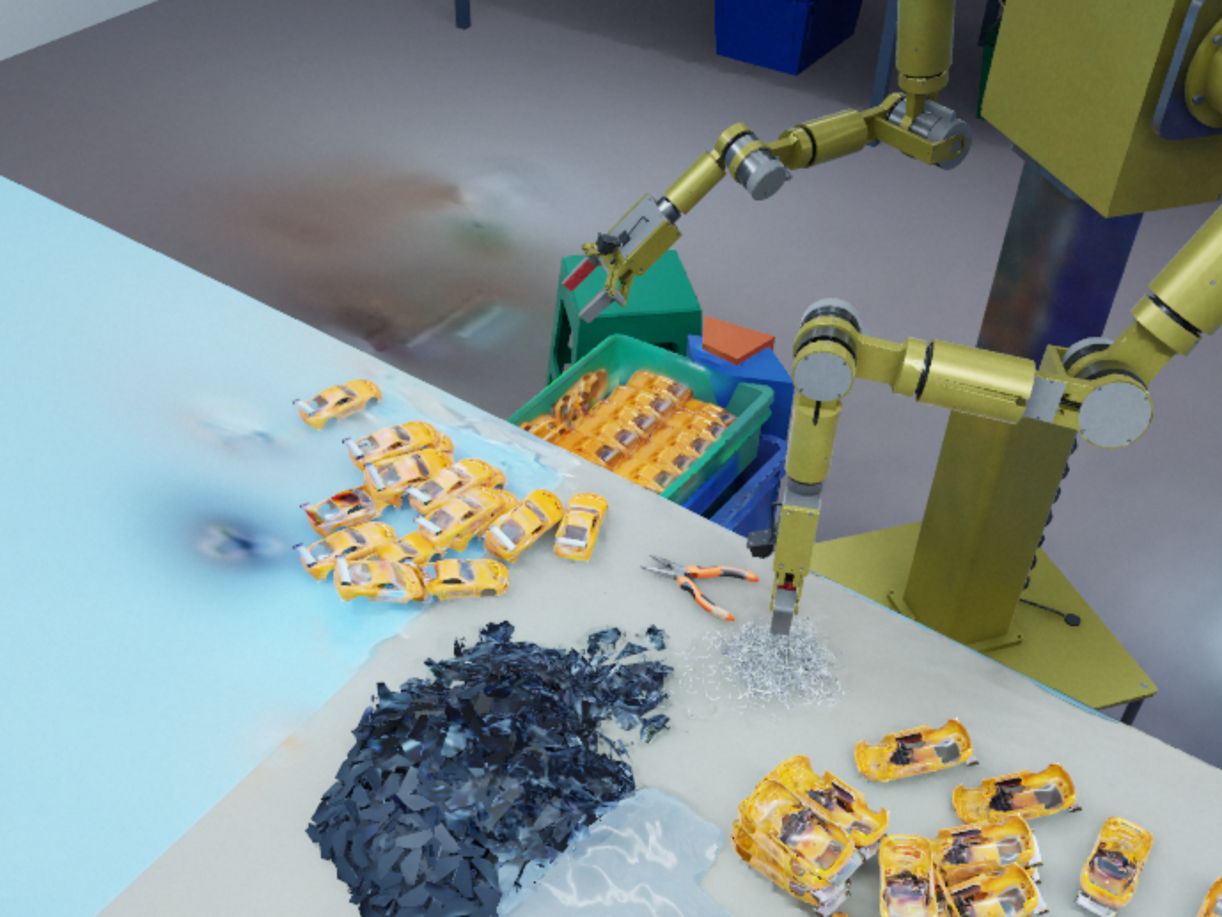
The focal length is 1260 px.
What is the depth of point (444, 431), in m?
1.887
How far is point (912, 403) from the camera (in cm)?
315.5
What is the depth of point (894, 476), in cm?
294.7
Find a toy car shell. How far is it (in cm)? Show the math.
Position in the image: (359, 389)
Opposite edges: (300, 417), (380, 388)
Size in pixels = √((380 − 300)² + (417 − 388)²) = 85 px
Physical size ≈ 13.1 cm
Depth = focal length × physical size / size in pixels = 1260 × 13.1 / 85 = 194.2 cm
